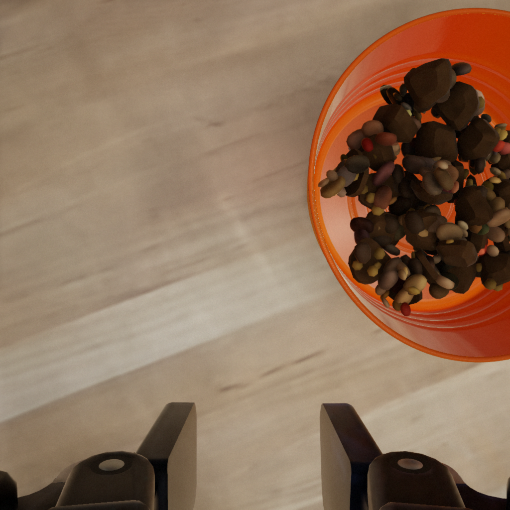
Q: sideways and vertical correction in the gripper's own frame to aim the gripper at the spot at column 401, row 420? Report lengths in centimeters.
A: Right by 6.1 centimeters and down by 2.9 centimeters
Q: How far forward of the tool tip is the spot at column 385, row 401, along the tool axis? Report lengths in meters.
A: ~0.114 meters
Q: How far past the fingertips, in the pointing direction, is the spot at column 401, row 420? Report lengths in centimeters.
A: ~11.5 centimeters
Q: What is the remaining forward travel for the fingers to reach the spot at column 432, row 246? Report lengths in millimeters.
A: ~101 millimeters
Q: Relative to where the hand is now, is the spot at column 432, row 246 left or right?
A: Right
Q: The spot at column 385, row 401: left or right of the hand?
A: Right
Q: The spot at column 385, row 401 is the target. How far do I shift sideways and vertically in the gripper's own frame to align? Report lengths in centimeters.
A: Right by 5.4 centimeters and down by 2.1 centimeters
